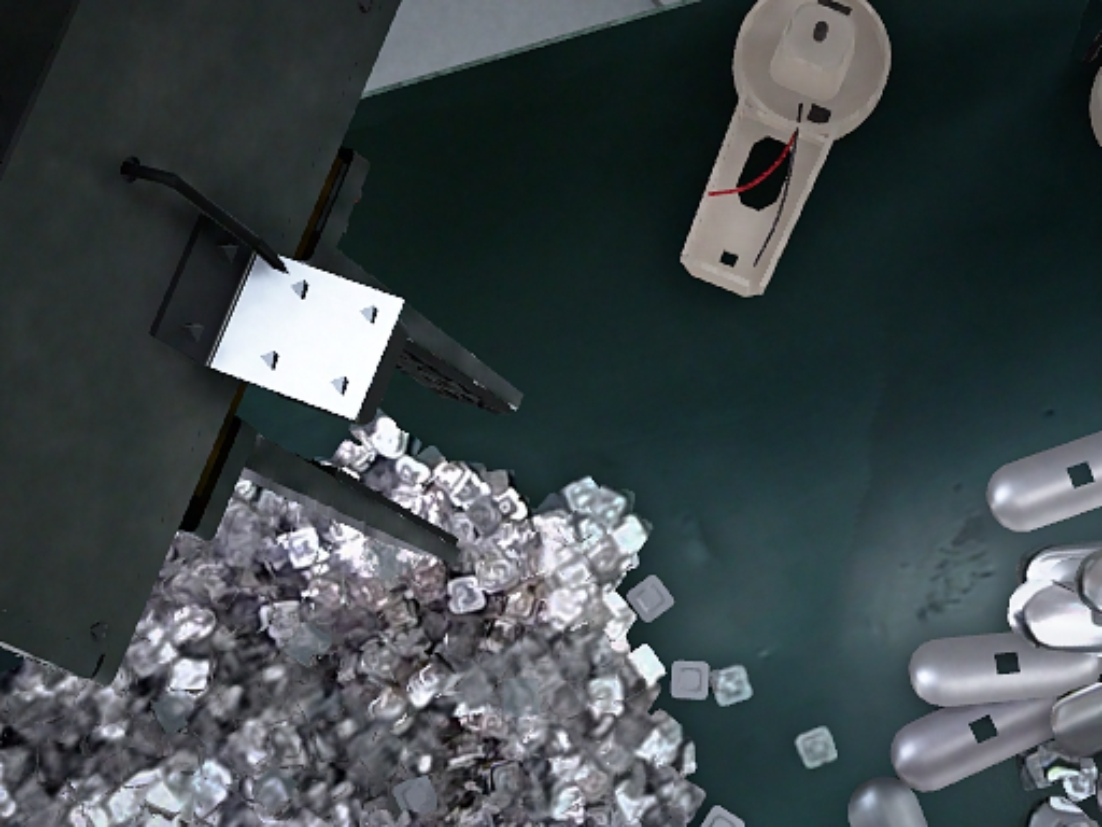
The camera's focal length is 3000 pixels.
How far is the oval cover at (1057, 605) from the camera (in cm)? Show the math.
True size ≈ 2.0 cm
Endpoints: (1052, 650), (1061, 581)
Apparent size = sqrt((1061 - 1052)^2 + (650 - 581)^2) = 70 px
Distance = focal length * true size / apparent size = 3000 * 2.0 / 70 = 85.7 cm
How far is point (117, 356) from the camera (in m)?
0.60
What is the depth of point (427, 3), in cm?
125.9
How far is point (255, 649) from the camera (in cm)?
82.3
